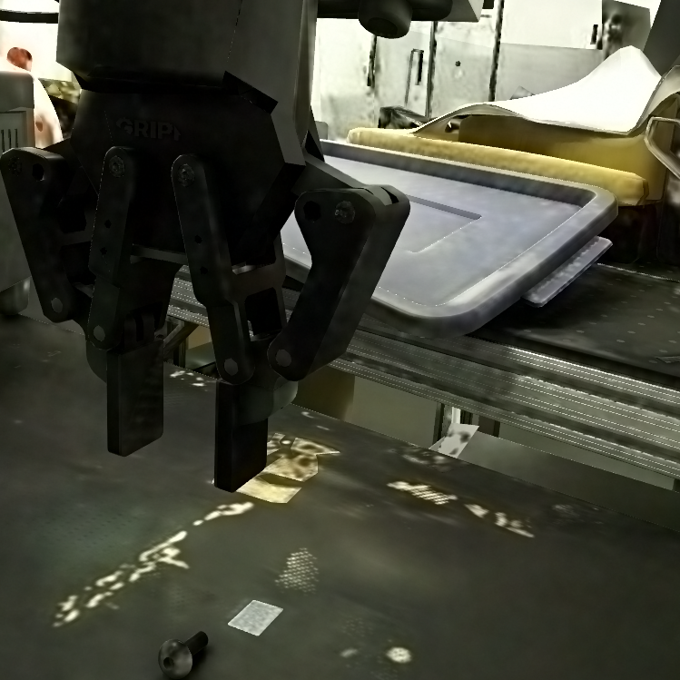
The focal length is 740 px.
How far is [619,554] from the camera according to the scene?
0.369 metres

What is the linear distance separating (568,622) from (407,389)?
0.213 metres

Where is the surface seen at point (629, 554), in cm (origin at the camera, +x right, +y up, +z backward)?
(14.4, -10.6, -36.9)

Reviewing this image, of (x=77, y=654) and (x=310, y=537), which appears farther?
(x=310, y=537)

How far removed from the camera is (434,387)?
495 mm

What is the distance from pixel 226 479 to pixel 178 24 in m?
0.136

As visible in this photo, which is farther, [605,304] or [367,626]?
[605,304]

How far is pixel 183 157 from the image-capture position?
207 millimetres

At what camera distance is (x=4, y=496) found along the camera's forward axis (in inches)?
15.32

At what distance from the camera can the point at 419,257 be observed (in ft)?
1.706

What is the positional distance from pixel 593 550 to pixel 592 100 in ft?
1.797

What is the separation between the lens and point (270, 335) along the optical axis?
0.765 feet

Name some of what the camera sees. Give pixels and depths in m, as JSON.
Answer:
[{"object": "dark grey screw", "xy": [178, 650], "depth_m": 0.275}, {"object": "white sheet", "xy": [622, 77], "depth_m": 0.753}]

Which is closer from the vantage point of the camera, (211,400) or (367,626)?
(367,626)

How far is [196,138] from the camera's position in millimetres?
212

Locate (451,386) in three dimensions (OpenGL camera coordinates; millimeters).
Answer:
(75, -30, -495)

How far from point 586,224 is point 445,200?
0.128 m

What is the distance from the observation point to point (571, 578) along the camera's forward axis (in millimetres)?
348
